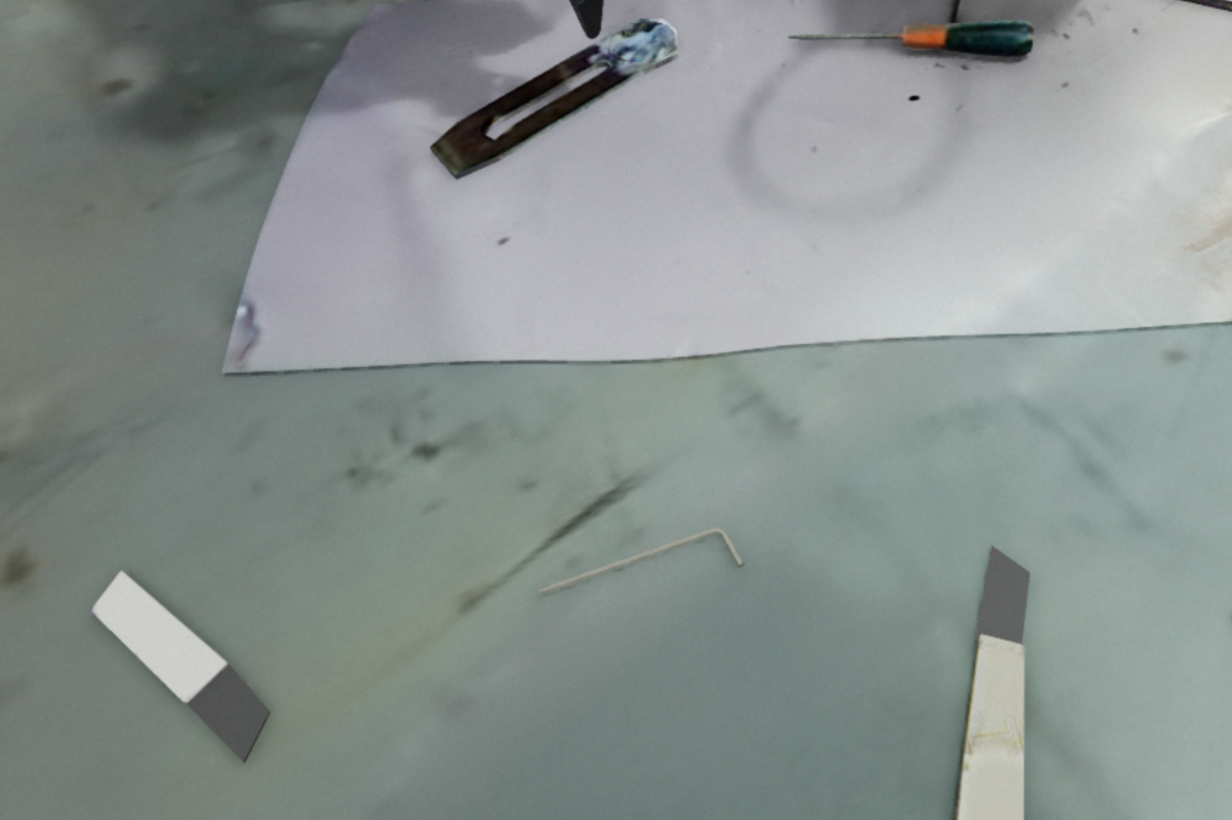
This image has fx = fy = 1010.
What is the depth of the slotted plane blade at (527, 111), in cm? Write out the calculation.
Physical span ≈ 15.8 cm
Endpoints: (441, 162), (673, 28)
Apparent span = √((673 - 441)² + (162 - 28)²) = 268 px
Distance = focal length × physical span / apparent span = 1010 × 15.8 / 268 = 59.5 cm
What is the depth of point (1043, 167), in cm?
50.4
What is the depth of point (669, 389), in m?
0.45
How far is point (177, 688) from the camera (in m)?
0.38
